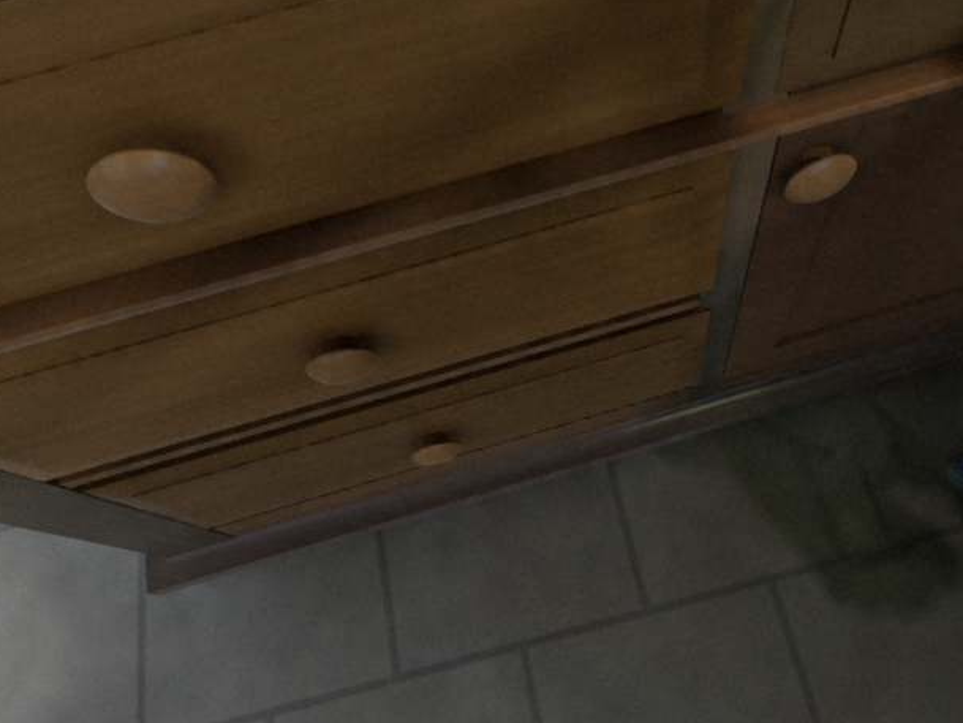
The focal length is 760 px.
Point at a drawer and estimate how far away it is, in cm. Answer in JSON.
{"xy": [250, 467], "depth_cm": 64.9}
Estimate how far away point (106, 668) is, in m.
0.883
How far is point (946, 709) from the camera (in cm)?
80.5
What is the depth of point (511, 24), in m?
0.304
